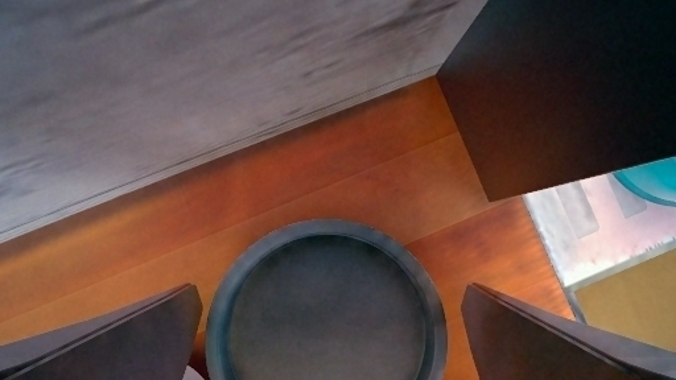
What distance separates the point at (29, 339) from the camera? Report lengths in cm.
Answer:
Approx. 7 cm
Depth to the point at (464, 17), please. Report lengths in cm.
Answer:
Approx. 11 cm
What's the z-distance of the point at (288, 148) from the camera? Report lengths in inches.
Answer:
Approx. 6 in
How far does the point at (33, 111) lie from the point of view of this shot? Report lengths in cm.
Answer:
Approx. 7 cm
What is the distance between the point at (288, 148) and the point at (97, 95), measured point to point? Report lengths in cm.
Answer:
Approx. 9 cm
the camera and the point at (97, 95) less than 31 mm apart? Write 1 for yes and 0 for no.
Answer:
0
